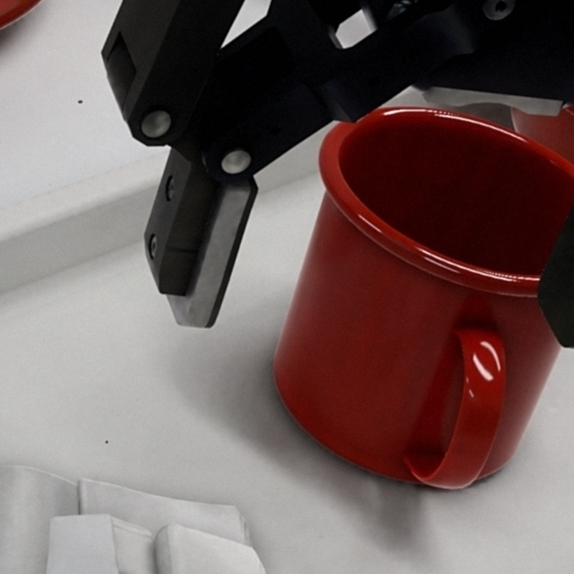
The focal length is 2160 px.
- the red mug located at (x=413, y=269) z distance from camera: 23.5 inches
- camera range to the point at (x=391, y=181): 26.2 inches
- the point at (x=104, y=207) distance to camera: 26.6 inches
